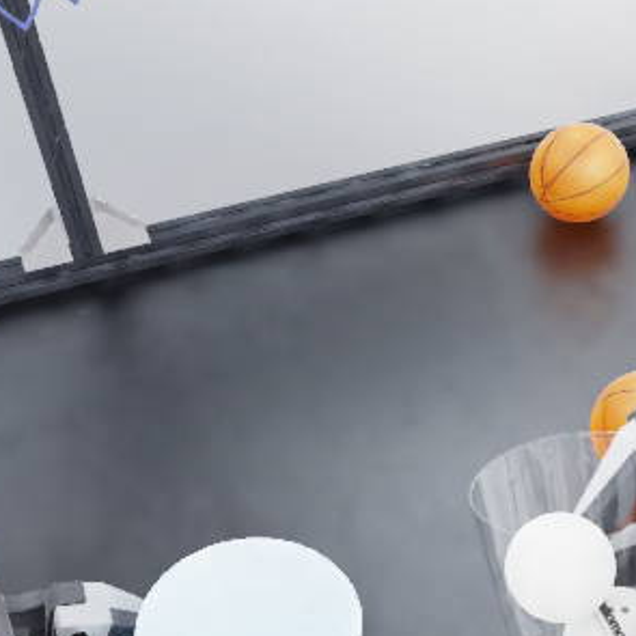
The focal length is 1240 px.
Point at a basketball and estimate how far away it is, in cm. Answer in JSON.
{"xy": [598, 171], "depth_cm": 82.3}
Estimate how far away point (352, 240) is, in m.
0.862
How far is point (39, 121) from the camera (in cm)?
74.5
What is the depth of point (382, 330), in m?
0.797
